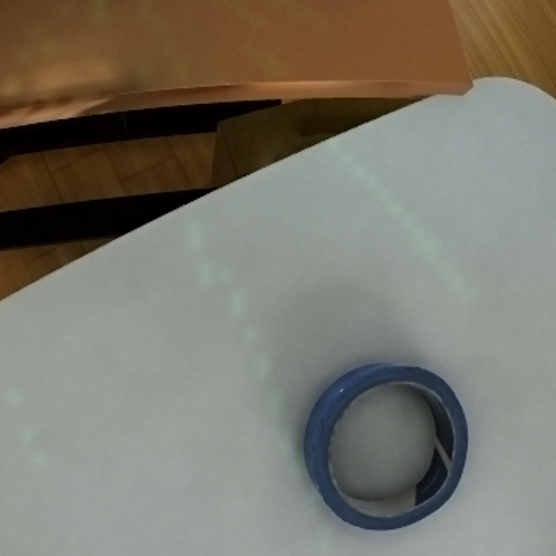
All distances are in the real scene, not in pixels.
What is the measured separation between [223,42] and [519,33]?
127.6 centimetres

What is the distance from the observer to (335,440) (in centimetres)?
29.6

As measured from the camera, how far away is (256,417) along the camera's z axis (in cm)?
29.0

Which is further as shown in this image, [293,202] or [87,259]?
[293,202]

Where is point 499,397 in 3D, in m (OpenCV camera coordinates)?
(0.146, 0.075, 0.316)

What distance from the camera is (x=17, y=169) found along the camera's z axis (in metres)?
0.989

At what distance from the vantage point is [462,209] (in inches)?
12.67

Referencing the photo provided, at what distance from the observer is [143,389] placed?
281 millimetres

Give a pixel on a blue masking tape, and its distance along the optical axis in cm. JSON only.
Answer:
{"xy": [378, 518], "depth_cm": 27.1}

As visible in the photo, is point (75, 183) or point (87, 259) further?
point (75, 183)

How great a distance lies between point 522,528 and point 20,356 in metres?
0.349

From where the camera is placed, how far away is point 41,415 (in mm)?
270

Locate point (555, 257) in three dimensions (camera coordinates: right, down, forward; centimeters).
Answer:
(19.4, -1.6, 33.1)

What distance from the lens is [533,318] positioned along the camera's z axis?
324 mm

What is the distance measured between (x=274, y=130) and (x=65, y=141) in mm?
432

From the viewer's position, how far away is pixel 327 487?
0.268 metres

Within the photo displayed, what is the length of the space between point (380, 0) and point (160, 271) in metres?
0.225

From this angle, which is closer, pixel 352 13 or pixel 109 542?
pixel 109 542
